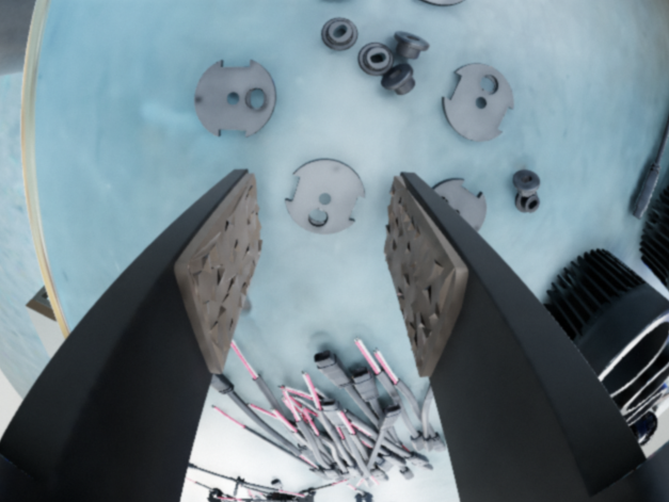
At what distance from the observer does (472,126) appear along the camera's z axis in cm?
7.8

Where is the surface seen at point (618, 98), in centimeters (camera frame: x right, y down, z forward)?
(11.1, -6.0, 6.9)

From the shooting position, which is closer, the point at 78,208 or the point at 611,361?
the point at 611,361

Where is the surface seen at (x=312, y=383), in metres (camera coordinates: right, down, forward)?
(-0.011, 0.064, 0.137)

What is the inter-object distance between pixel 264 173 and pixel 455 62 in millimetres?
67

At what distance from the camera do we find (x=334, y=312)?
11.7 centimetres

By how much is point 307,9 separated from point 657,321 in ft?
0.505

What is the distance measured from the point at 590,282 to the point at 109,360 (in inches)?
5.80

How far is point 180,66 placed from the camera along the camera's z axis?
69 mm

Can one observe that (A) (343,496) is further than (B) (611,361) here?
Yes

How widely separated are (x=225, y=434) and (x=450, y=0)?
261mm

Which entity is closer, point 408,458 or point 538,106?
point 538,106

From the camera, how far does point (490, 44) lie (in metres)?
0.067

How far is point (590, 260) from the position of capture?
0.331 feet

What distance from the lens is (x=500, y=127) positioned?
80 millimetres

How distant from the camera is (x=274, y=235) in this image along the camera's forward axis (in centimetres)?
9.9

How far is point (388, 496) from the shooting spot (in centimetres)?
29.0
